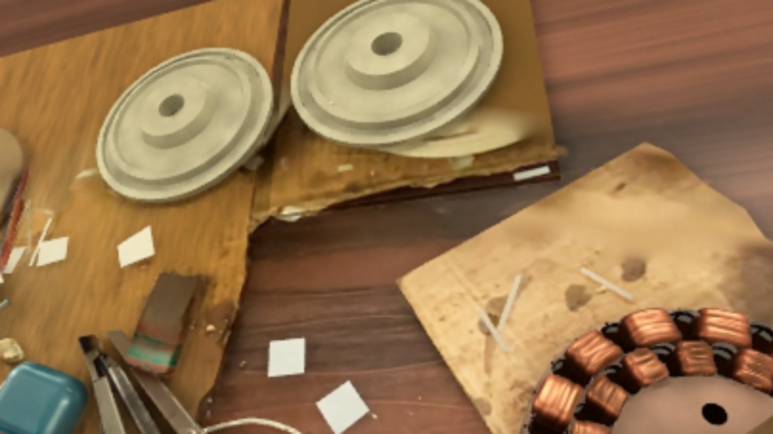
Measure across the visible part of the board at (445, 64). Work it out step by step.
Actual size ≈ 16.5 cm
Opposite edges: (281, 88), (538, 51)
Apparent size = sqrt((538 - 281)^2 + (88 - 51)^2) = 260 px
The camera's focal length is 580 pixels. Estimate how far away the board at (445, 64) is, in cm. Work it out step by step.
Distance from the camera = focal length * actual size / apparent size = 580 * 16.5 / 260 = 36.8 cm
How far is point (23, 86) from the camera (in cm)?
50.2
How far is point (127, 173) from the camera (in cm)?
39.3
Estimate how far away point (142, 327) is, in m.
0.334
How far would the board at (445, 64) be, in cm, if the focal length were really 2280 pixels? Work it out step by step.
Distance from the camera = focal length * actual size / apparent size = 2280 * 16.5 / 260 = 144.7 cm
